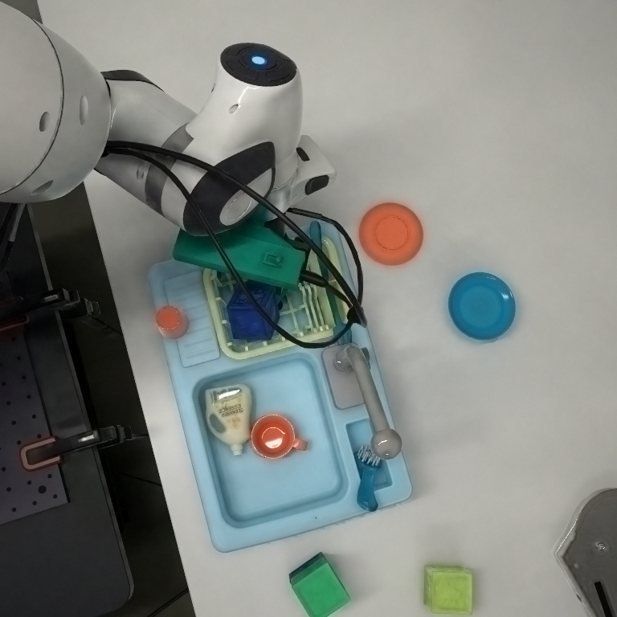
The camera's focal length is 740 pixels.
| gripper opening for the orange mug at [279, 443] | 5.8 centimeters |
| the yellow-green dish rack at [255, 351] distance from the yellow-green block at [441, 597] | 40.8 centimeters |
